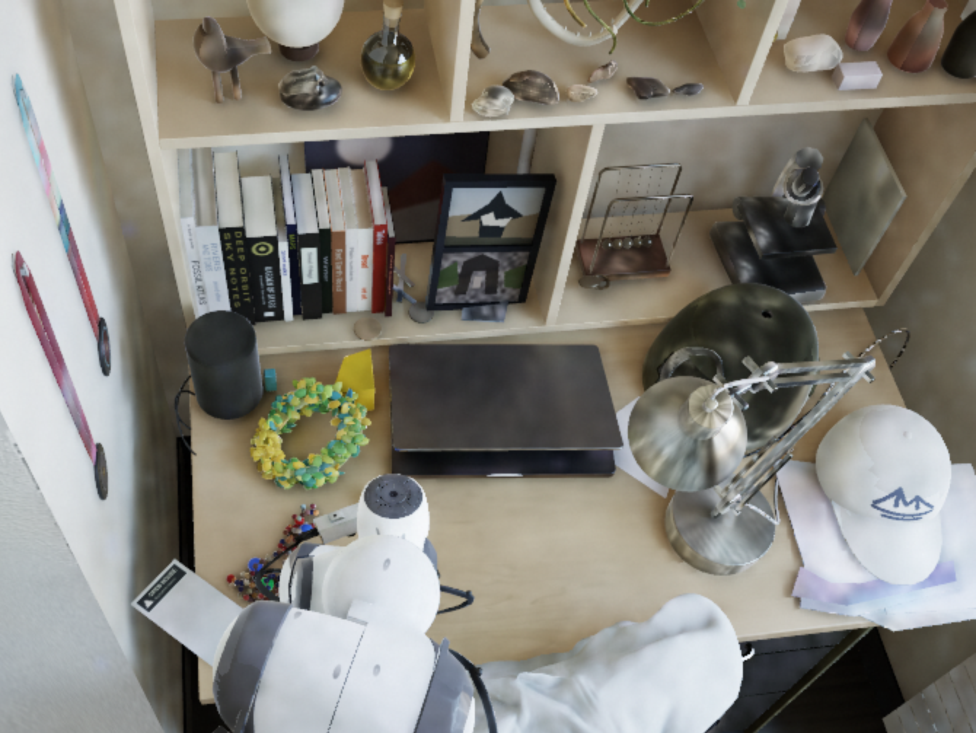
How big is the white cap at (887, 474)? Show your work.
Actual size ~ 26.8 cm
Edges: (859, 409), (929, 573)
Apparent size = sqrt((929 - 859)**2 + (573 - 409)**2) = 178 px
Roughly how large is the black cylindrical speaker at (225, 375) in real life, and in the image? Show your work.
Actual size ~ 18.0 cm
Edges: (216, 310), (231, 419)
Apparent size = sqrt((231 - 216)**2 + (419 - 310)**2) = 110 px
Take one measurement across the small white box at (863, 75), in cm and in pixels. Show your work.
Actual size ~ 6.5 cm
Edges: (832, 77), (882, 74)
Apparent size = sqrt((882 - 832)**2 + (77 - 74)**2) = 50 px
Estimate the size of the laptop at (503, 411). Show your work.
Actual size ~ 35.3 cm
Edges: (390, 411), (614, 411)
Apparent size = 614 - 390 = 224 px
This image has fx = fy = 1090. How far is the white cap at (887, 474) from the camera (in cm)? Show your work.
Distance from the camera = focal length * actual size / apparent size = 1090 * 26.8 / 178 = 164.1 cm
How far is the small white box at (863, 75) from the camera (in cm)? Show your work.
Distance from the camera = focal length * actual size / apparent size = 1090 * 6.5 / 50 = 141.7 cm
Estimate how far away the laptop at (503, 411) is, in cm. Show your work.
Distance from the camera = focal length * actual size / apparent size = 1090 * 35.3 / 224 = 171.8 cm
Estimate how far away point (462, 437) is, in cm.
166.1
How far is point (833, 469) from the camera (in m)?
1.686
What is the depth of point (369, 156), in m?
1.764
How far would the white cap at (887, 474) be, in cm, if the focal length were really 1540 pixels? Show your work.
Distance from the camera = focal length * actual size / apparent size = 1540 * 26.8 / 178 = 231.9 cm
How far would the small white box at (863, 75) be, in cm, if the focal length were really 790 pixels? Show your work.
Distance from the camera = focal length * actual size / apparent size = 790 * 6.5 / 50 = 102.7 cm
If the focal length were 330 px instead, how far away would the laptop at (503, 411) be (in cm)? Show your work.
Distance from the camera = focal length * actual size / apparent size = 330 * 35.3 / 224 = 52.0 cm
